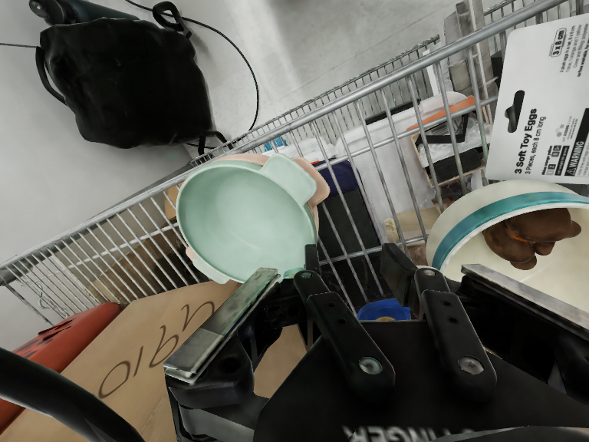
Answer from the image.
Can you tell if point x=531, y=244 is closer to the camera than point x=581, y=39? Answer yes or no. Answer: No.
Of point x=144, y=117 and point x=452, y=312, which sits deeper in the scene? Answer: point x=144, y=117
What's the spatial distance between point x=581, y=39 and point x=531, y=244 in millimeters? Answer: 137
Give me the depth of point x=93, y=70. (in millimeters) Answer: 645
Give me the depth of point x=348, y=25. (in millimeters) Answer: 774
camera to point x=150, y=41 distance pls
(in millimeters) Answer: 721
